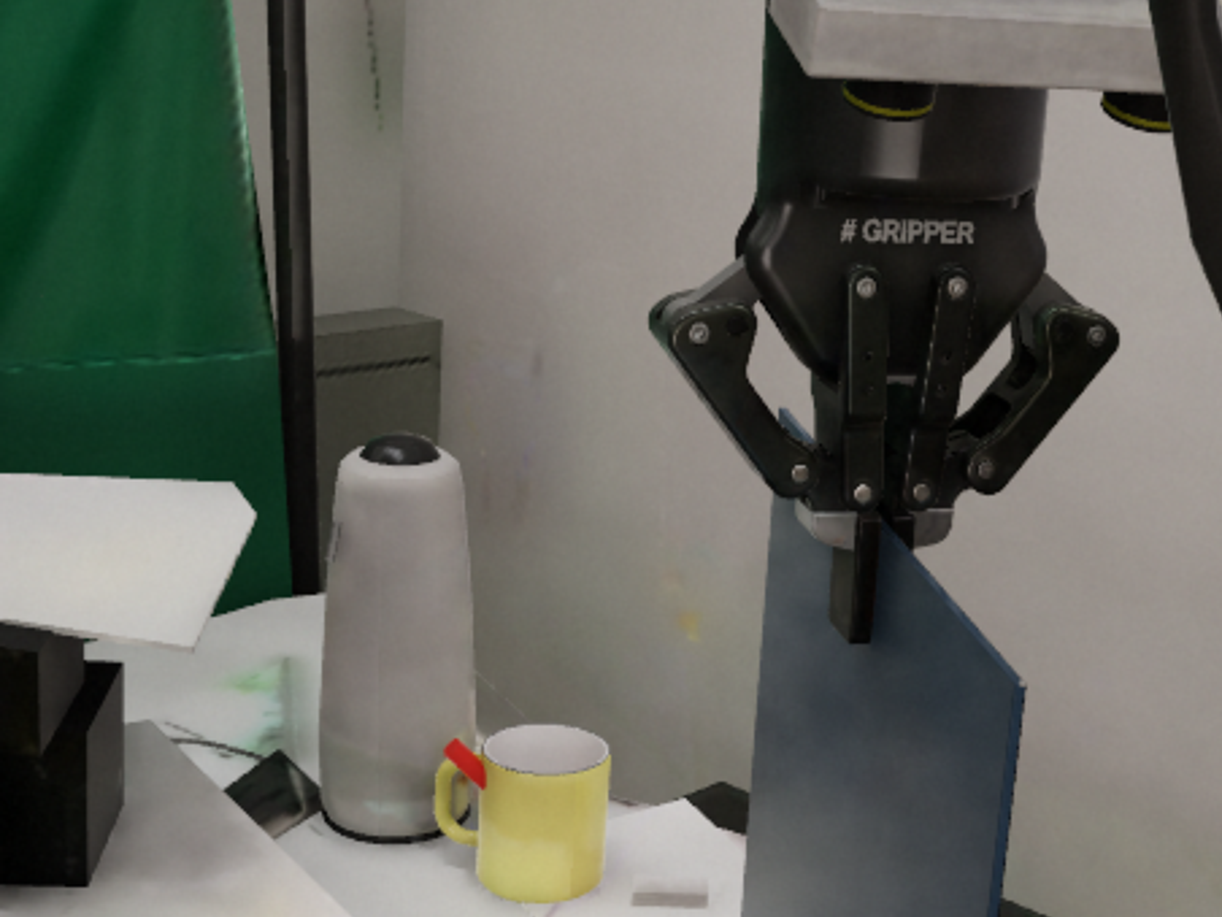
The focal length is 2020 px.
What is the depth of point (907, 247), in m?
0.530
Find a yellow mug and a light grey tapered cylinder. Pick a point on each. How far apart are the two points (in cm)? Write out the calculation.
Yellow mug: pixel (536, 842), depth ~ 126.7 cm
Light grey tapered cylinder: pixel (412, 558), depth ~ 129.3 cm
Offset in the image plane ~ 19.6 cm
Depth offset = 129.3 - 126.7 = 2.6 cm
Distance = sqrt(offset in the image plane**2 + depth offset**2) = sqrt(19.6**2 + 2.6**2) = 19.8 cm
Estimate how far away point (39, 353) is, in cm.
155.3
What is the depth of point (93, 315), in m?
1.580
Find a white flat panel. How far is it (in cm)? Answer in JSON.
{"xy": [158, 569], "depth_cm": 108.5}
